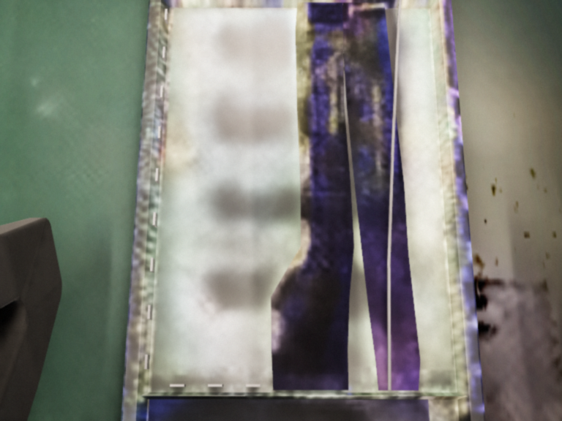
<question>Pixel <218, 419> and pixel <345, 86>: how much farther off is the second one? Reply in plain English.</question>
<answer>Around 2.2 cm, I think.</answer>
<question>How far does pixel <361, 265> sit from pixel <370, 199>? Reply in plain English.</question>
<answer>I'd say 1.6 cm.</answer>
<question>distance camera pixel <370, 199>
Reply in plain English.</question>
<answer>It's roughly 15.0 cm from the lens.</answer>
